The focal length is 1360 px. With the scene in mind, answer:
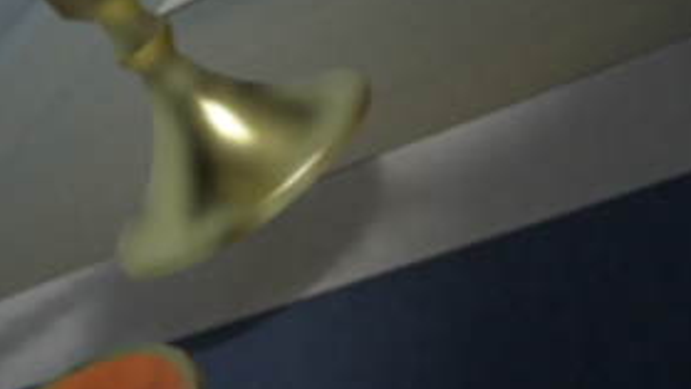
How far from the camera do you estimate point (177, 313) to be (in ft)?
1.00

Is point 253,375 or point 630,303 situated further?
point 253,375

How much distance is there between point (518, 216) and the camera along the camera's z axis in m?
0.25

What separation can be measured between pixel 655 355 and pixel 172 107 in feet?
0.40

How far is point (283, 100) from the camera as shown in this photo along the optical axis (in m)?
0.28

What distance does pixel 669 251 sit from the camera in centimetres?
21.9

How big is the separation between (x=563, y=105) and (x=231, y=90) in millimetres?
68

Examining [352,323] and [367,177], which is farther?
[367,177]

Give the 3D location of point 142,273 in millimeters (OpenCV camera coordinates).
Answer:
(-42, 16, 279)

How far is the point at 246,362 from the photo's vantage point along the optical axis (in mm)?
268

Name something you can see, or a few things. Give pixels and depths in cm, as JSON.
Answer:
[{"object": "brass candle holder", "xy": [206, 199], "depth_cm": 27.4}]

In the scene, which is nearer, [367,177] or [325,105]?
[325,105]

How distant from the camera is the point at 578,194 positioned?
0.815 ft

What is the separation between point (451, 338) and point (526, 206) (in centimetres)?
3.4

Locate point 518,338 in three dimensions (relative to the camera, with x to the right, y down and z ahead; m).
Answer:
(0.028, 0.023, 0.223)

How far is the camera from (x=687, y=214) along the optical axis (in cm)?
22.4

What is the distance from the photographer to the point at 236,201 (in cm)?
26.9

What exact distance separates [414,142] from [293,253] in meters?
0.04
